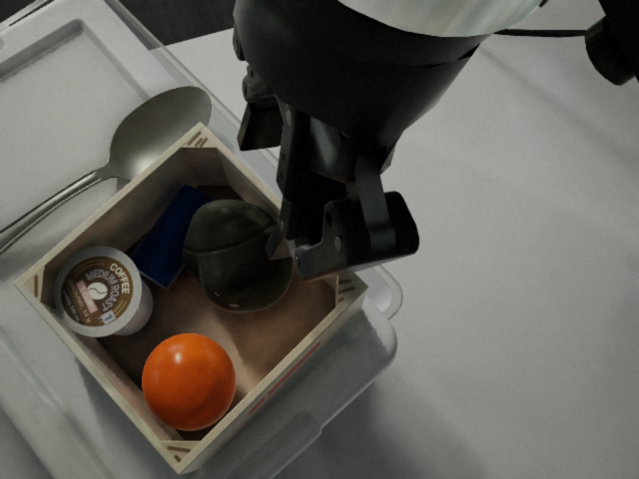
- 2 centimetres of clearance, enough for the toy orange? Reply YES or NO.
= NO
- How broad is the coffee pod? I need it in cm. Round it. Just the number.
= 6
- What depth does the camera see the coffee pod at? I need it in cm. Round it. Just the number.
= 36
